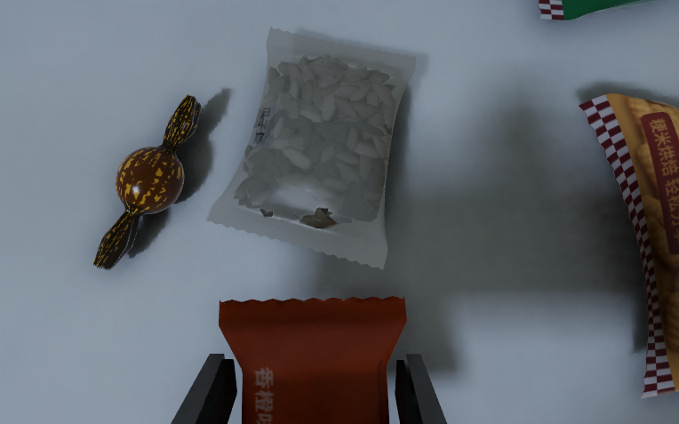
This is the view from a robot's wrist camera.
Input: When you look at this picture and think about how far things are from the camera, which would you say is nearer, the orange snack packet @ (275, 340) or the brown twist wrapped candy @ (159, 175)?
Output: That would be the orange snack packet.
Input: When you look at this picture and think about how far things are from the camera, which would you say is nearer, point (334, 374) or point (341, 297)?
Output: That would be point (334, 374).
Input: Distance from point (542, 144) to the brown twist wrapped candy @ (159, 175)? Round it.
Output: About 6 in.
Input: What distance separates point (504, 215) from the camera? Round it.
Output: It's 6 in away.
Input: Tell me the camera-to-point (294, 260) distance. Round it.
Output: 6 in, roughly.
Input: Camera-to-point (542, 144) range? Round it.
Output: It's about 7 in away.
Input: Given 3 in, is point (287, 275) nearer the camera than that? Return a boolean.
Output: False
